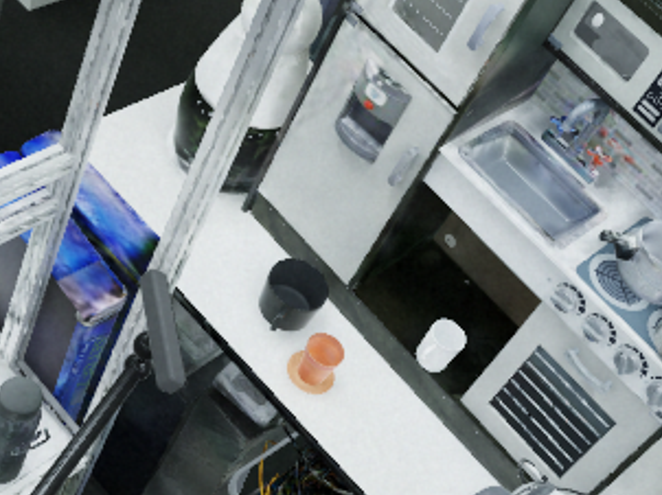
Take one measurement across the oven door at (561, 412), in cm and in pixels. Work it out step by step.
True size ≈ 28.2 cm
Edge pixels: (499, 350), (615, 466)
Apparent size = √((615 - 499)² + (466 - 350)²) = 164 px
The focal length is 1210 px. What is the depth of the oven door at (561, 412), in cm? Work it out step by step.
Depth = focal length × true size / apparent size = 1210 × 28.2 / 164 = 208.1 cm
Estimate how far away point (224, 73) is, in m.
2.391
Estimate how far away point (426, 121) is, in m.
2.123
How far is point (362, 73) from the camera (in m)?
2.174
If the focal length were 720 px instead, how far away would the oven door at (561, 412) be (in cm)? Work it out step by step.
Depth = focal length × true size / apparent size = 720 × 28.2 / 164 = 123.8 cm
